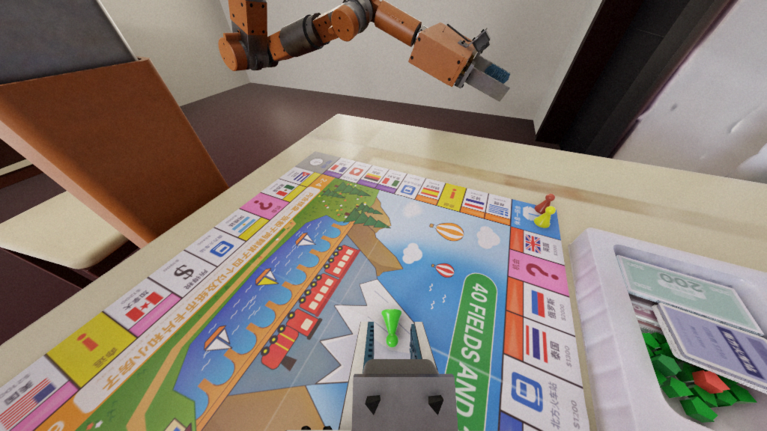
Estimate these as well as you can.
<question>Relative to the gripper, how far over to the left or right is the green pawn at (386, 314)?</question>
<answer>Approximately 0.003 m left.</answer>
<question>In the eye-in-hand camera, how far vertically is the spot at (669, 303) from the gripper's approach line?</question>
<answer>0.007 m up.</answer>
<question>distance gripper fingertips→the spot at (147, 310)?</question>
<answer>About 0.219 m.</answer>
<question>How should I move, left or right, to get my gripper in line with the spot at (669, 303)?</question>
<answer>Should be right.</answer>
